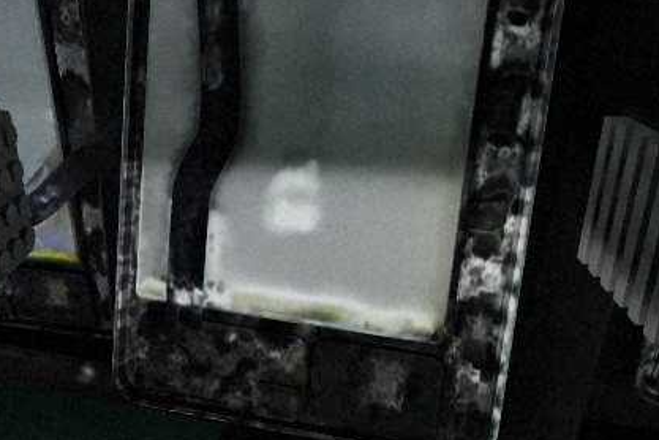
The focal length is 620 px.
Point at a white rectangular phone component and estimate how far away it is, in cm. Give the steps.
Pixel: (425, 147)
Edges: (123, 122), (543, 140)
Size in the image = √((543 − 123)² + (140 − 122)²) = 420 px
Real size ≈ 7.7 cm
Distance from the camera = focal length × real size / size in the image = 620 × 7.7 / 420 = 11.4 cm
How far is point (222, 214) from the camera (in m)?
0.115
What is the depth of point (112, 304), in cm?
15.8
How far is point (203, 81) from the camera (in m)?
0.111
